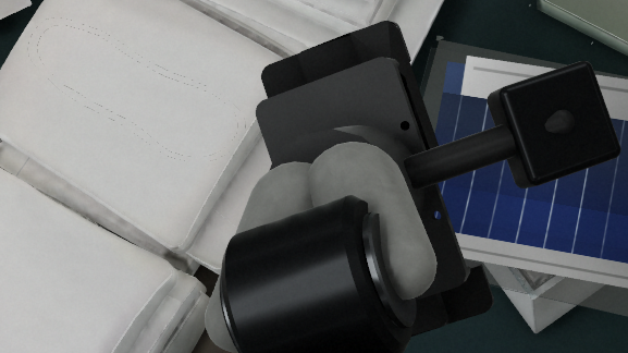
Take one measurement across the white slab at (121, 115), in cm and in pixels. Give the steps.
True size ≈ 17.9 cm
Edge pixels: (78, 183), (192, 6)
Size in the image = √((192 - 78)² + (183 - 6)²) = 211 px
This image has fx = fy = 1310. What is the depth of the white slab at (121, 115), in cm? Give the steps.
Depth = focal length × true size / size in the image = 1310 × 17.9 / 211 = 111.1 cm
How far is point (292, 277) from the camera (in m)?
0.43
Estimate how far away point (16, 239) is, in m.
1.03
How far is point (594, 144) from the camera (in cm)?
52.6
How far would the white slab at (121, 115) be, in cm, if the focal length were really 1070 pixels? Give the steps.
Depth = focal length × true size / size in the image = 1070 × 17.9 / 211 = 90.8 cm
